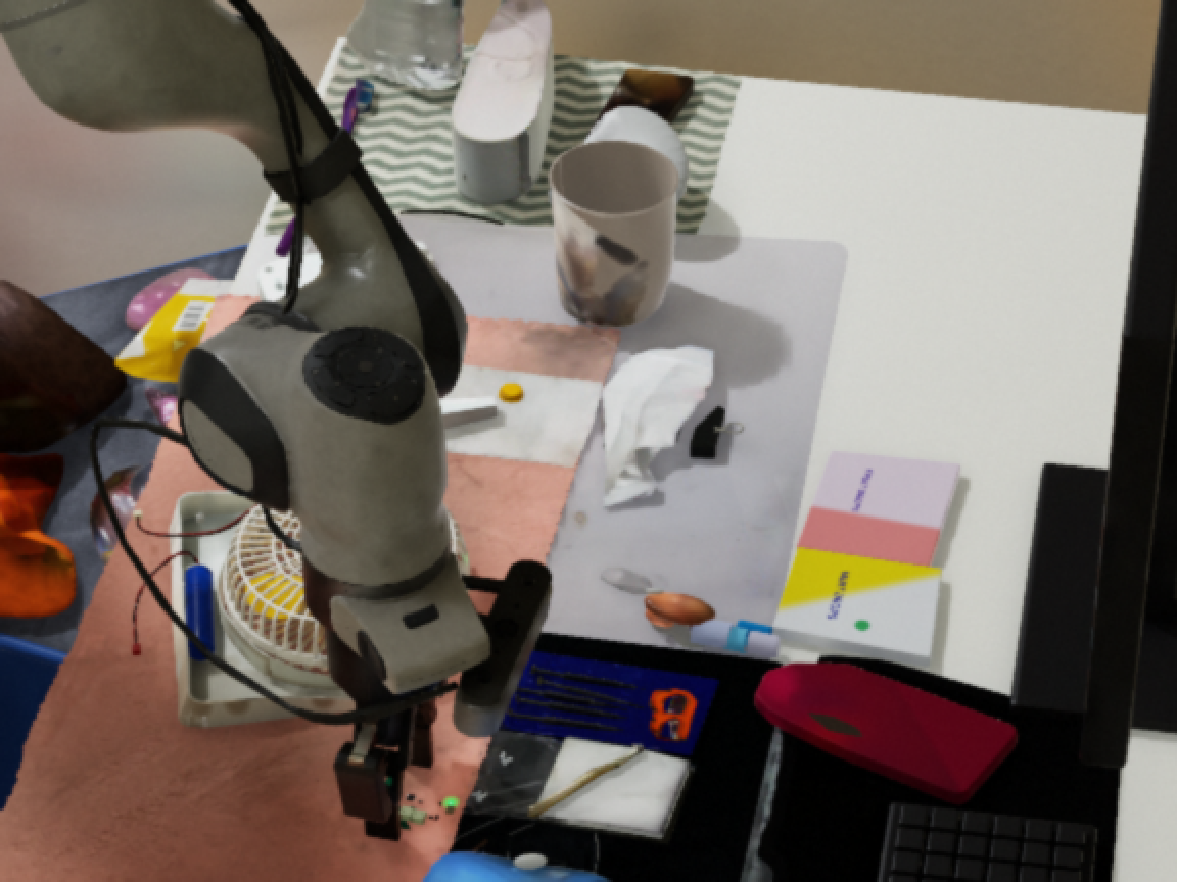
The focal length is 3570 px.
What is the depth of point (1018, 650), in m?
2.339
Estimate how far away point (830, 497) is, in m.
2.449
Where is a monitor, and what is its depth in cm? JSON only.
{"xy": [1106, 586], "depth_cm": 200.0}
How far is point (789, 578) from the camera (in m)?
2.386
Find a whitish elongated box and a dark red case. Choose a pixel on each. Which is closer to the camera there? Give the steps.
Whitish elongated box: pixel (507, 113), depth ≈ 268.7 cm
Dark red case: pixel (875, 713), depth ≈ 228.7 cm
Comparison: 228.7 < 268.7
Closer to the camera: dark red case
